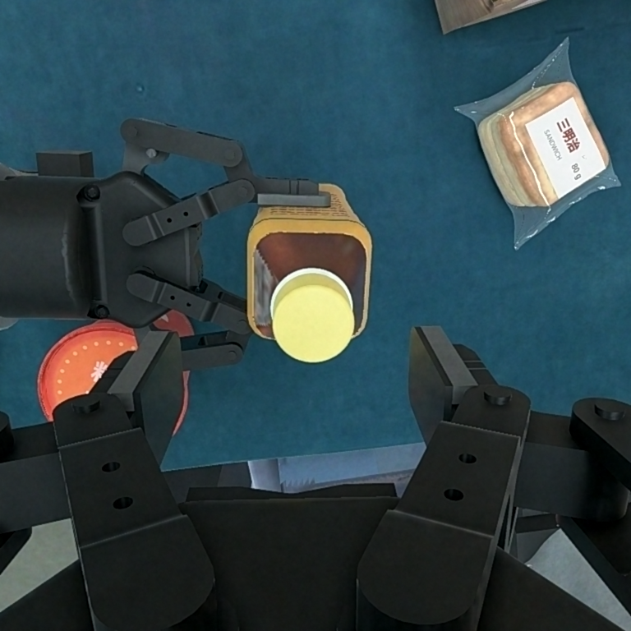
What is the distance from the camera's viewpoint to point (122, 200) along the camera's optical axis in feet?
0.992

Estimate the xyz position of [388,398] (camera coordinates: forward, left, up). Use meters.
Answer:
(0.612, -0.074, -0.084)

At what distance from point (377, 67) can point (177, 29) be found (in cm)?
17.0

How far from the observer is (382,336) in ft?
1.934

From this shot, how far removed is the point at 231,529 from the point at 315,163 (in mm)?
483

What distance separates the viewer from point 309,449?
2.070 ft

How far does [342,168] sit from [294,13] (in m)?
0.131

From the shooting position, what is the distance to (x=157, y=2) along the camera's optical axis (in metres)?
0.492

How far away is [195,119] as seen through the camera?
52.2 cm

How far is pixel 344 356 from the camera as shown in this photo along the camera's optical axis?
0.597 m

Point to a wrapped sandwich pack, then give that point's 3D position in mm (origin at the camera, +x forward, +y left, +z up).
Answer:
(516, 124), at (466, -156, 148)

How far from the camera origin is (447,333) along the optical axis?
1.933 feet

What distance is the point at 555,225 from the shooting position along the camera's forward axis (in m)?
0.555

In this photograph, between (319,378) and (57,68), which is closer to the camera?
(57,68)

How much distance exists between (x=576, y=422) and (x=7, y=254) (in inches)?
10.40

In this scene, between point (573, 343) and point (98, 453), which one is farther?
point (573, 343)

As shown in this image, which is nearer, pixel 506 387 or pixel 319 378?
pixel 506 387

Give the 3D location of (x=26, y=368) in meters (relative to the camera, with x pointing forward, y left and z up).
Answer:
(0.598, 0.287, -0.053)
